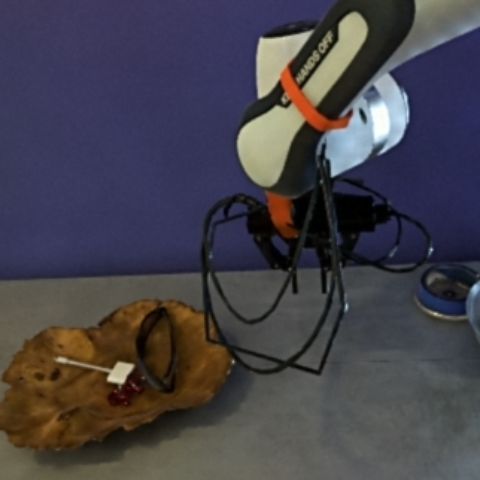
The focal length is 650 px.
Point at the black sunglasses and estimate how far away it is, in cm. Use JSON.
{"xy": [139, 346], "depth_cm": 91.9}
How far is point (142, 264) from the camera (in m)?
1.14
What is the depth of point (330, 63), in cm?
51.1
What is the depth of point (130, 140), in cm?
100.1
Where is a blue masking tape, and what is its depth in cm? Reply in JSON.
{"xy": [473, 276], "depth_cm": 100.0}
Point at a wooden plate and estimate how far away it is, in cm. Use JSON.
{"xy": [66, 407], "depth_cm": 86.3}
